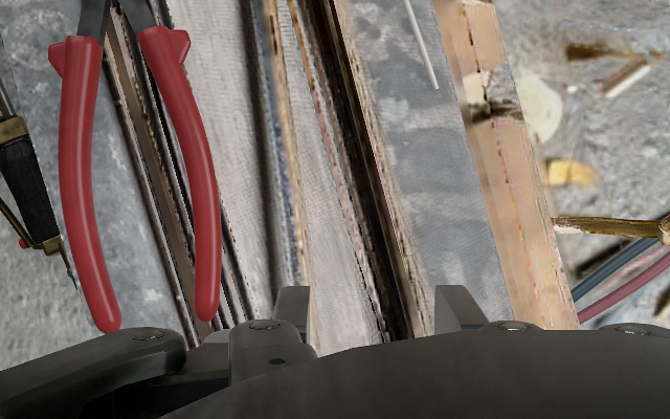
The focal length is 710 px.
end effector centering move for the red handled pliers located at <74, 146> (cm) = left by 11.3, up by 4.0
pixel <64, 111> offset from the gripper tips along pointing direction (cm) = 12.4
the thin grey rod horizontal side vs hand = right
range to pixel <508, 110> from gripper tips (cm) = 23.7
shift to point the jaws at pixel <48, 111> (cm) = left by 12.9, up by 5.4
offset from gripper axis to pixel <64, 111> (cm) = left by 11.7, up by 5.4
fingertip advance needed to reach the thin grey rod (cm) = 14.3
